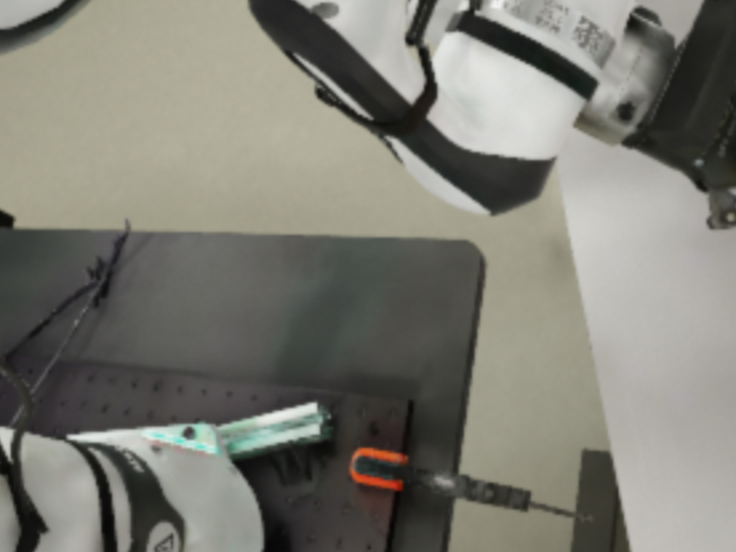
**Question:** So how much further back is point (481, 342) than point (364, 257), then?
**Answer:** roughly 104.4cm

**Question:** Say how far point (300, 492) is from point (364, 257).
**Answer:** roughly 20.1cm

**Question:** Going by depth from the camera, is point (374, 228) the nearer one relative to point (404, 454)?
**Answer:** no

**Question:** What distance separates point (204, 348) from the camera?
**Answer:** roughly 84.9cm

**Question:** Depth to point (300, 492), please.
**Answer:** roughly 75.4cm

